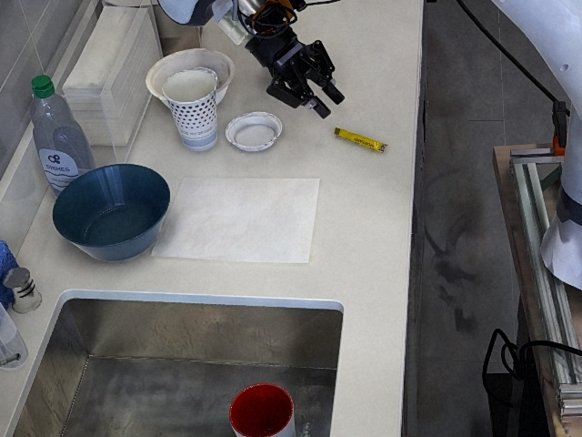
From where this photo was taken, how far away is the shallow round white dish at (258, 134)?
A. 1.6 meters B. 2.2 meters

A. 1.6 meters

need distance the dish soap bottle at (54, 125) to the patterned paper cup at (199, 104)
In m, please. A rough figure will do.

0.2 meters

the depth at the patterned paper cup at (199, 104)?
A. 0.8 meters B. 1.5 meters

B. 1.5 meters

Okay, how far behind the dish soap bottle at (54, 125) does point (486, 103) sit?
A. 1.6 meters B. 2.8 meters

A. 1.6 meters

